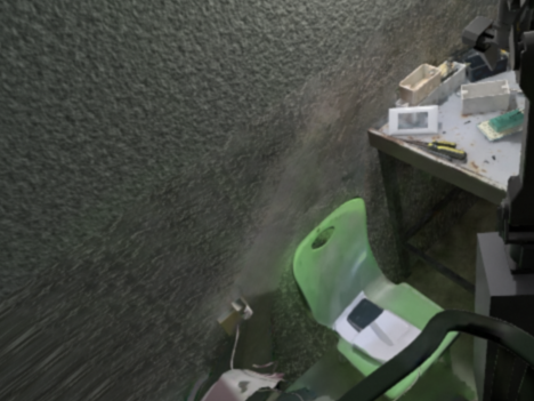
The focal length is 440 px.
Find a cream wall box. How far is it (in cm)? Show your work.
Pixel: (431, 74)
Endpoints: (401, 99), (438, 68)
Size in pixels = √((438 - 401)² + (99 - 68)²) = 48 px
Actual size ≈ 11.9 cm
Depth = focal length · actual size / size in pixels = 440 · 11.9 / 48 = 109.1 cm
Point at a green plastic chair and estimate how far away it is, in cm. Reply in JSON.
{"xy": [333, 270], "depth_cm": 123.2}
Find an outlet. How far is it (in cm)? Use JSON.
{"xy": [499, 128], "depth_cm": 100.3}
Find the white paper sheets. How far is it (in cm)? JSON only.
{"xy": [372, 336], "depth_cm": 118.2}
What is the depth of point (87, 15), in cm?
63.2
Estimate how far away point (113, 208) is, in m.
0.792
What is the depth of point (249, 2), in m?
0.777
